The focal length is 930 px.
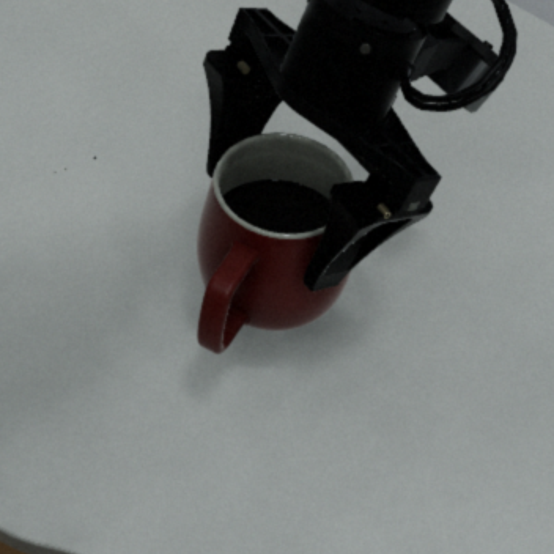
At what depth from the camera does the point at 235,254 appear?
1.567ft

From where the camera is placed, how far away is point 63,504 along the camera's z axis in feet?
1.643

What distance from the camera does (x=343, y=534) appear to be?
1.646 feet

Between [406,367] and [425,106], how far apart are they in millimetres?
219

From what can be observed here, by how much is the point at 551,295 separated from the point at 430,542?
7.93 inches

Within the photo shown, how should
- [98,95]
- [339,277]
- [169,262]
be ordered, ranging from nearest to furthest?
[339,277], [169,262], [98,95]

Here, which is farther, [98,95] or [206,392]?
[98,95]

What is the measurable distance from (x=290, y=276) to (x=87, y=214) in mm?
200

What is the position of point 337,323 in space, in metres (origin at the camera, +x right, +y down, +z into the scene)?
(0.038, 0.029, 0.590)

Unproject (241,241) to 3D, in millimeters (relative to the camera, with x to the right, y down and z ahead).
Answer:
(-18, -18, 481)

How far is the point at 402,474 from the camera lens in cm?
52.7

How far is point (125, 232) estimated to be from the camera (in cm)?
62.4

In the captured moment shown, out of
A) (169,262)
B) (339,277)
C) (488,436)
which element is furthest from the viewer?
(169,262)

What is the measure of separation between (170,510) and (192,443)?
4.3cm

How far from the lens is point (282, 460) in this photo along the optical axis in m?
0.527

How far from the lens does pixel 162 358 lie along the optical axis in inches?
22.20

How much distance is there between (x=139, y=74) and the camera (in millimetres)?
723

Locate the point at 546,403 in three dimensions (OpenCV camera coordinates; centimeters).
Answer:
(16.4, 7.7, 56.4)

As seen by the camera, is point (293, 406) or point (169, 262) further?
point (169, 262)

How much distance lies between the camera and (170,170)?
66.2cm

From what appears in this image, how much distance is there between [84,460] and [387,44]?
0.907 ft

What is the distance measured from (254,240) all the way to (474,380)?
0.599 ft

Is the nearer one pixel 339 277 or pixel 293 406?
pixel 339 277
